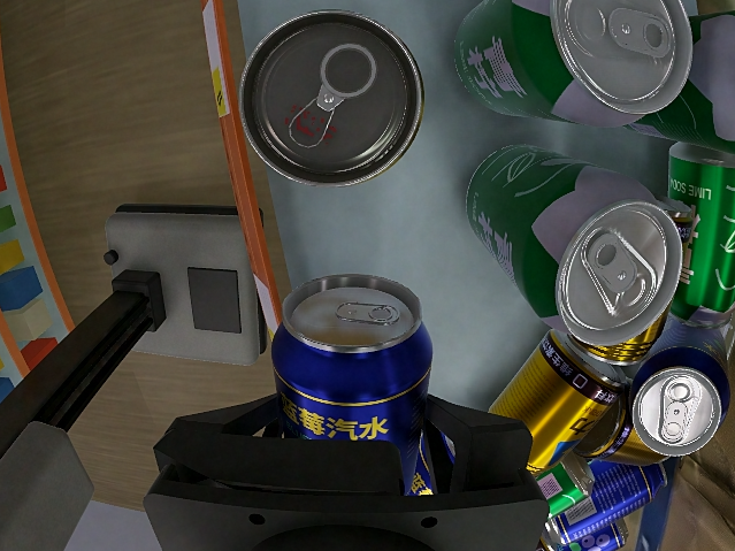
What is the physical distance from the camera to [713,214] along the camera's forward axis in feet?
0.561

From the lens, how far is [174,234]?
1.026 meters

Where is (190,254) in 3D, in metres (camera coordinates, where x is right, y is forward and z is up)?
(-0.487, 1.051, 0.057)

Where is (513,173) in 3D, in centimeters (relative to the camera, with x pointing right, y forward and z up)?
(6.4, 16.7, 4.5)

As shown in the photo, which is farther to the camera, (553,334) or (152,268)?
(152,268)

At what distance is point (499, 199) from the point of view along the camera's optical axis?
0.547 ft

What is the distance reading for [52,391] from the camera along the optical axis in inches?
23.77

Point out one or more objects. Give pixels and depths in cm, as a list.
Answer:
- green can (614, 245): 11.7 cm
- gold can (370, 91): 12.2 cm
- blue can (684, 365): 17.1 cm

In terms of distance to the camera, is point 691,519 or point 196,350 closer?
point 691,519

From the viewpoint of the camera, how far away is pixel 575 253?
120 millimetres

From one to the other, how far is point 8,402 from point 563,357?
2.897 ft

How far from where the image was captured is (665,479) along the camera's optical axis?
0.851 ft

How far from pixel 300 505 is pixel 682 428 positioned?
0.692 ft

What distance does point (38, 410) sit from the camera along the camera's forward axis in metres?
0.555

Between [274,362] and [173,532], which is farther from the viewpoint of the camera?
[274,362]

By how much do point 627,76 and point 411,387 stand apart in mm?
128

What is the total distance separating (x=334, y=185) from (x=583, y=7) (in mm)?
98

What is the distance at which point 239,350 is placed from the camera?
1174mm
